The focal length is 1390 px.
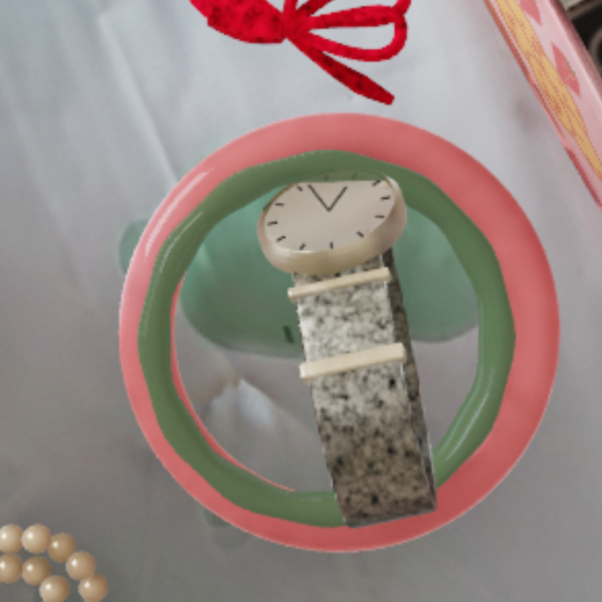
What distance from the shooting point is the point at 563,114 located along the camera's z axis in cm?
26.5

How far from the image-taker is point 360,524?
241 millimetres

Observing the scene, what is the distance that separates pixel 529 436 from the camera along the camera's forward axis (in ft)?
0.875

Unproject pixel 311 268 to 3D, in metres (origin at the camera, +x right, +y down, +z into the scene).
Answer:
(0.002, -0.006, 0.242)

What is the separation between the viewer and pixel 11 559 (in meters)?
0.274

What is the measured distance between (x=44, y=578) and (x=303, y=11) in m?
0.120

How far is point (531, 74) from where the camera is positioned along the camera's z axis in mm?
274

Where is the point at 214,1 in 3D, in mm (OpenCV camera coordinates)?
(-16, -56, 265)

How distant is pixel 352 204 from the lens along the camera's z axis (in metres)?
0.250

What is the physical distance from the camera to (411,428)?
9.12 inches

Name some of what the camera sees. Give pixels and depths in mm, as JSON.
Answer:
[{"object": "wristwatch", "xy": [370, 395], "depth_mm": 233}, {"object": "green bangle", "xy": [202, 461], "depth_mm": 251}]

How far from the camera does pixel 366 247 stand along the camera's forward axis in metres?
0.240

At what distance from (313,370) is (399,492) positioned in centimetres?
2.5
